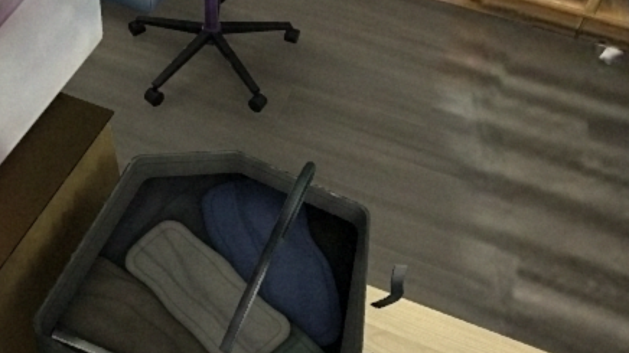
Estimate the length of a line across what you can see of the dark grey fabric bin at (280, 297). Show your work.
Actual size: about 39.4 cm
Edge pixels: (53, 284), (366, 284)
Apparent size = 366 - 53 = 313 px
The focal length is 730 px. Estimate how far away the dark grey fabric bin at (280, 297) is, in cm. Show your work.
Depth = focal length * actual size / apparent size = 730 * 39.4 / 313 = 91.9 cm
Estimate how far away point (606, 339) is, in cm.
212.6
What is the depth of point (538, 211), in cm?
240.3
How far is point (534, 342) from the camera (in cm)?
211.3
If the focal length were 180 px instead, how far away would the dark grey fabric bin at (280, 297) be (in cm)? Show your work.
Depth = focal length * actual size / apparent size = 180 * 39.4 / 313 = 22.7 cm
